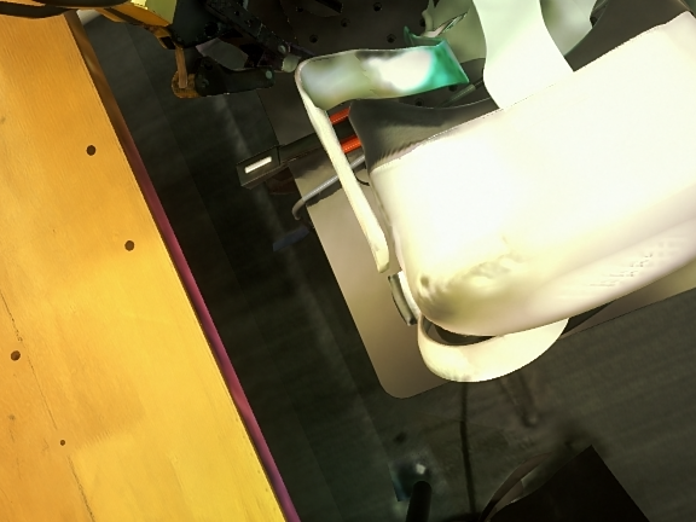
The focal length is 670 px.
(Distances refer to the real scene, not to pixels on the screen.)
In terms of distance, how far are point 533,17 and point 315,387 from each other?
115.0cm

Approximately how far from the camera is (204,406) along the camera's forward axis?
499 millimetres

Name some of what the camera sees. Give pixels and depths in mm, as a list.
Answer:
- white vr headset (596, 198): 247 mm

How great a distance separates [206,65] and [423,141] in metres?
0.168

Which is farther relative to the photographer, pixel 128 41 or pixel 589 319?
pixel 128 41

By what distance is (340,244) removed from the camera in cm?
49.7

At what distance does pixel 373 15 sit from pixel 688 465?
1.126 meters

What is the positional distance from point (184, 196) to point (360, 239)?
99.4 cm

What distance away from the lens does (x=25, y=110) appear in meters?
0.524

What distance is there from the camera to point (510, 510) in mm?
1254

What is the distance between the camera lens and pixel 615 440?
1.267 meters

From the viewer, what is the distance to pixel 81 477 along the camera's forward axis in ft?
1.694

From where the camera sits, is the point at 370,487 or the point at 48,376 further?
the point at 370,487

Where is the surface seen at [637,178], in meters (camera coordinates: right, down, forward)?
(0.105, -0.030, 0.245)

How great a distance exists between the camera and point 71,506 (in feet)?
1.698

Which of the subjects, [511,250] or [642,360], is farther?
[642,360]

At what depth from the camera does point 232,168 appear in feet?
4.575

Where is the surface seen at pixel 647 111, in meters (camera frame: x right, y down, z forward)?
(0.113, -0.056, 0.254)
